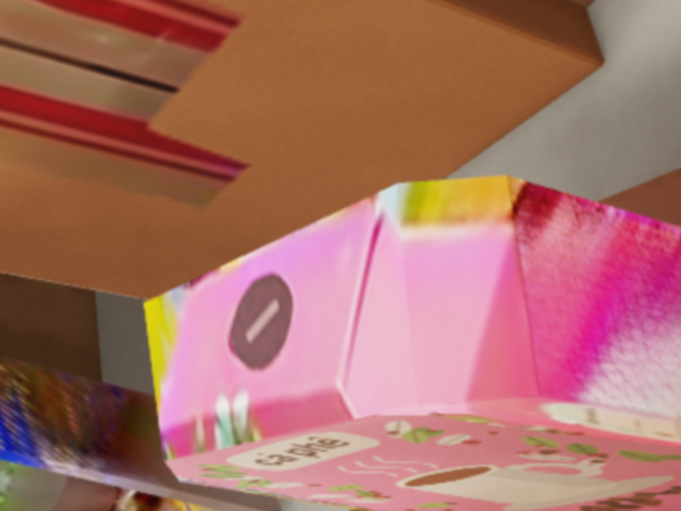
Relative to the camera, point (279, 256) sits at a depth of 35 centimetres.
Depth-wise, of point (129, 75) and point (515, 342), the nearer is point (515, 342).
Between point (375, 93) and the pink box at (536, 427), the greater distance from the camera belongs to point (375, 93).
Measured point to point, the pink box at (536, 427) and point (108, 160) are 26 centimetres apart.
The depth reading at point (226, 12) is 48 centimetres.
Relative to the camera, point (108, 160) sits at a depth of 55 centimetres.
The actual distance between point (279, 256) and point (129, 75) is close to 17 centimetres.
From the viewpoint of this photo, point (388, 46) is 52 centimetres away.
